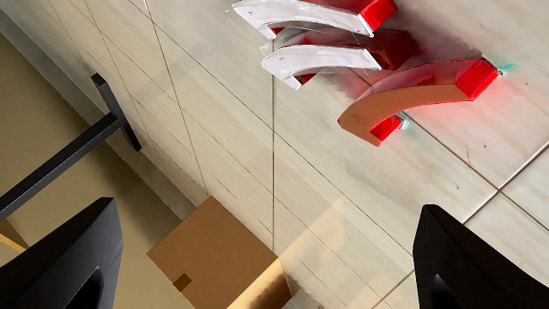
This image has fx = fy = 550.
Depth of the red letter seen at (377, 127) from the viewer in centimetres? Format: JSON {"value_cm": 72.2}
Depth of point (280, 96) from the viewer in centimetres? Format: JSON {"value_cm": 98.7}
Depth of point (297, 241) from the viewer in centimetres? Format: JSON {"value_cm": 166.6}
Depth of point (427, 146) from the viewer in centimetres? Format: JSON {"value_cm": 72.6}
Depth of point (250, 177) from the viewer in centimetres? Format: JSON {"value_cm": 155.5}
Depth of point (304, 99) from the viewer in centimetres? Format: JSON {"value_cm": 91.9}
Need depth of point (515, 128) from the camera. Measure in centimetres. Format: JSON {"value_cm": 57.0}
